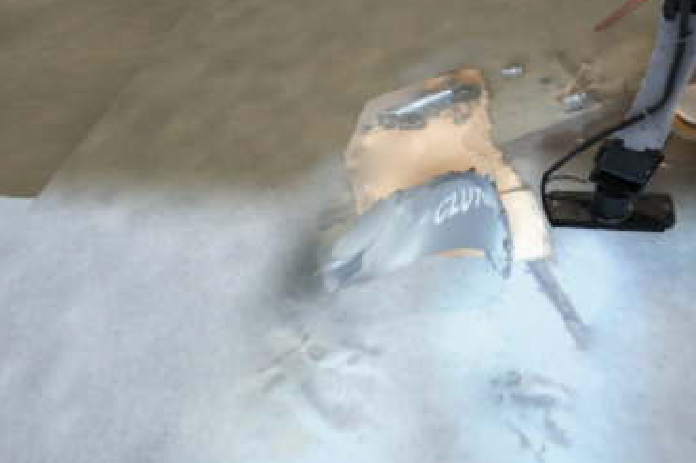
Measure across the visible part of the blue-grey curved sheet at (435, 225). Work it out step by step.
True size: about 32.9 cm
Edges: (335, 240), (507, 215)
Size in the image = sqrt((507 - 335)^2 + (240 - 215)^2) = 174 px
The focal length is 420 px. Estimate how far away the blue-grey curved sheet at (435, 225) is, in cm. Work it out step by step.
Distance from the camera = focal length * true size / size in the image = 420 * 32.9 / 174 = 79.4 cm
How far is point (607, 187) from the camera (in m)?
0.697
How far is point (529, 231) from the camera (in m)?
0.788
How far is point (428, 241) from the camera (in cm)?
71.5
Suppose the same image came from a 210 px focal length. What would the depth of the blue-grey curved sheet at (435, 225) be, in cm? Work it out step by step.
Distance from the camera = focal length * true size / size in the image = 210 * 32.9 / 174 = 39.7 cm
